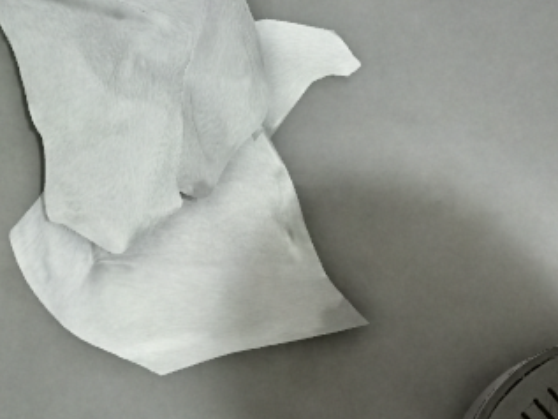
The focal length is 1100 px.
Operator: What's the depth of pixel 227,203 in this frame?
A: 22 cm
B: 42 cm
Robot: B
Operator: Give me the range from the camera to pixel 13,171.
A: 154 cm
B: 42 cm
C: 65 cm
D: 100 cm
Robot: B
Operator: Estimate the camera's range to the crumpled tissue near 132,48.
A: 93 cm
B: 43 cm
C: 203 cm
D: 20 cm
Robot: B
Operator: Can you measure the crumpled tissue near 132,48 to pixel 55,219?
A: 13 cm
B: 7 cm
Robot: B
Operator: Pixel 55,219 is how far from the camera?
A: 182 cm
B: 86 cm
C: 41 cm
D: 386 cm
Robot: C
